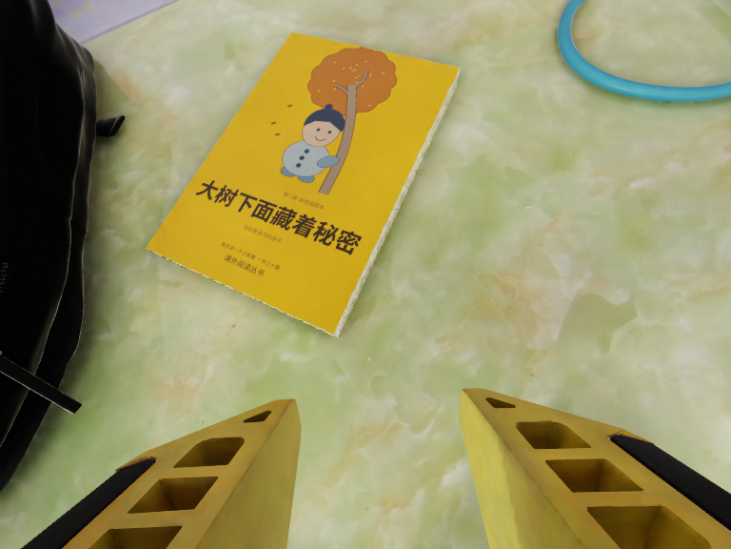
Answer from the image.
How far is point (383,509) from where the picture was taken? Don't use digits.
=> Seventeen centimetres
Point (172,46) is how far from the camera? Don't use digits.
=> Thirty centimetres
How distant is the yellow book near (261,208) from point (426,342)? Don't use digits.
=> Thirteen centimetres
